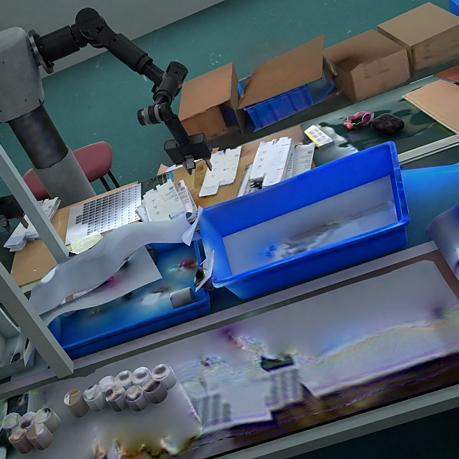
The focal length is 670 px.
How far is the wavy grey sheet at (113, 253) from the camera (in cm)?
216.1
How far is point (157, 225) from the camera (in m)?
2.146
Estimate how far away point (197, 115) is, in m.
3.897
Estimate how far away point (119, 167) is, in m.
4.291
